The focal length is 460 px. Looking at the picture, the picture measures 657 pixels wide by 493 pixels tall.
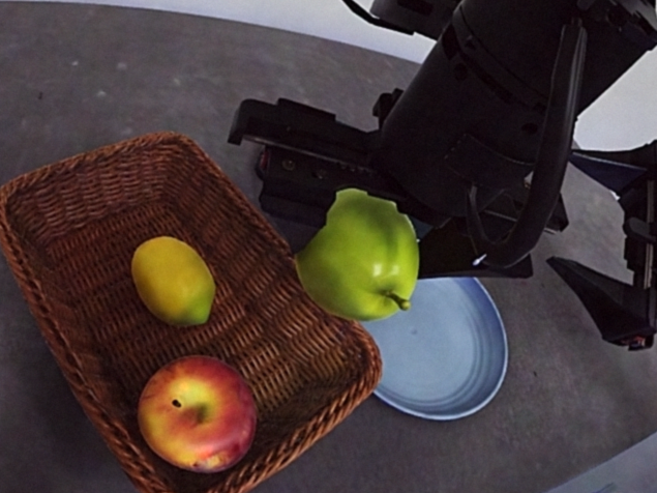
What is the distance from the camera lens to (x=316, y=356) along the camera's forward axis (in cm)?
35.2

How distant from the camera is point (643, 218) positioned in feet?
0.983

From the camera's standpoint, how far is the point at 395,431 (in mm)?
368

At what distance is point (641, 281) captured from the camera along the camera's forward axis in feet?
0.936

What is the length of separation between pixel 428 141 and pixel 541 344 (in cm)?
43.3

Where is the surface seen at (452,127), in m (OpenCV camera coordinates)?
(0.041, -0.040, 0.147)

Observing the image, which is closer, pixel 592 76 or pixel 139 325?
pixel 592 76

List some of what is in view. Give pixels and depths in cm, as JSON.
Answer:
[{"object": "red peach", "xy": [177, 410], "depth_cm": 24.5}, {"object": "yellow lemon", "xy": [162, 272], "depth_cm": 30.6}]

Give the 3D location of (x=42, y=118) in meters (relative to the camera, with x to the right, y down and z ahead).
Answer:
(-0.319, -0.145, 0.434)

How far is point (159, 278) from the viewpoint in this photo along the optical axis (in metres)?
0.305

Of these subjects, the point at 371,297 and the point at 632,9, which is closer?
the point at 632,9

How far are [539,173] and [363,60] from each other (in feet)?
2.434

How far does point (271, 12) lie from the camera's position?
0.723m

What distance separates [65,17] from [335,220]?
0.626m

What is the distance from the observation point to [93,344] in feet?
0.992

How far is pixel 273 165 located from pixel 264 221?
203 mm

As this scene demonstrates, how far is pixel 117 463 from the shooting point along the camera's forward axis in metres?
0.272

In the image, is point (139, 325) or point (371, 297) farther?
point (139, 325)
